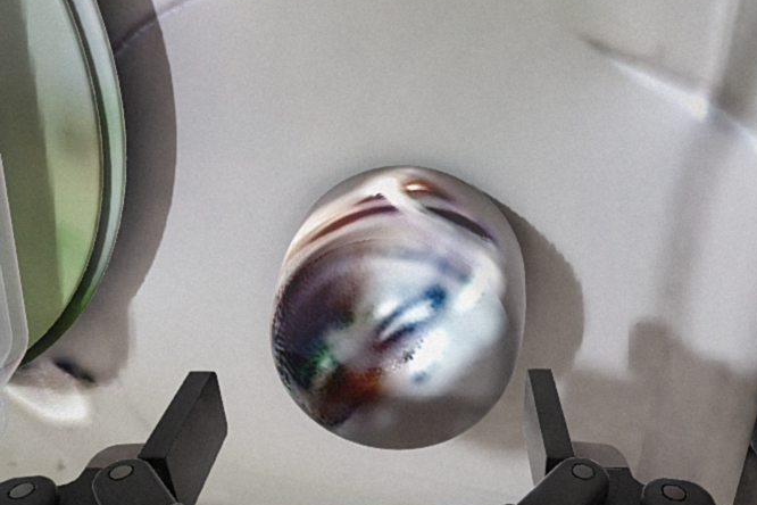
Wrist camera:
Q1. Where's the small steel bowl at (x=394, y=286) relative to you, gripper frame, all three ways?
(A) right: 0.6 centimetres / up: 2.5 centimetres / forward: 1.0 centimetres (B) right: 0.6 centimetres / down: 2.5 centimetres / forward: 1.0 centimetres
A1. (A) right: 0.6 centimetres / up: 2.5 centimetres / forward: 1.0 centimetres

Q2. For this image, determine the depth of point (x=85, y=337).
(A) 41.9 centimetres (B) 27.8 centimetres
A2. (B) 27.8 centimetres

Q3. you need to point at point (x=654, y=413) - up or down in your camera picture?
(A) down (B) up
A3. (A) down

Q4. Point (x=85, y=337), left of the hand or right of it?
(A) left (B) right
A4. (A) left

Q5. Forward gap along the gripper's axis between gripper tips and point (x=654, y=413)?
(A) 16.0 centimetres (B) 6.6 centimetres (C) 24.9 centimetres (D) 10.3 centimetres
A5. (B) 6.6 centimetres

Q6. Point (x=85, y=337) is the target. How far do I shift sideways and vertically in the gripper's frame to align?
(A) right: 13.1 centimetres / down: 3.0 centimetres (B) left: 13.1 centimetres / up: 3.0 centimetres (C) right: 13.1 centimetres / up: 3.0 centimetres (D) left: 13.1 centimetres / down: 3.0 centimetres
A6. (D) left: 13.1 centimetres / down: 3.0 centimetres

